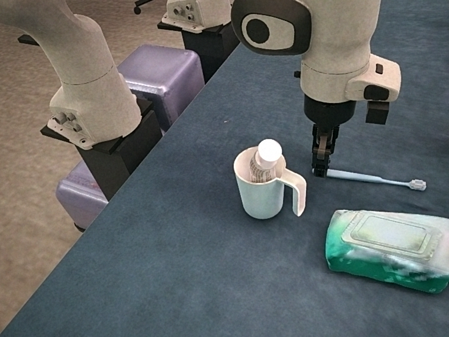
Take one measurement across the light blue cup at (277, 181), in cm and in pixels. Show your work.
Physical size ≈ 10.0 cm
Edge pixels: (238, 184), (304, 179)
Size in the image = √((304 - 238)² + (184 - 179)²) = 66 px
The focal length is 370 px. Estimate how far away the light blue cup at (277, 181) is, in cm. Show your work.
Distance = focal length · physical size / size in the image = 370 · 10.0 / 66 = 56.1 cm
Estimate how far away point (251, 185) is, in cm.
54.7
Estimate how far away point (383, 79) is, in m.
0.479
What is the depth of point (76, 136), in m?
0.811
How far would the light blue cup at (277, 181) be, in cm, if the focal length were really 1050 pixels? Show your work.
Distance = focal length · physical size / size in the image = 1050 · 10.0 / 66 = 159.1 cm
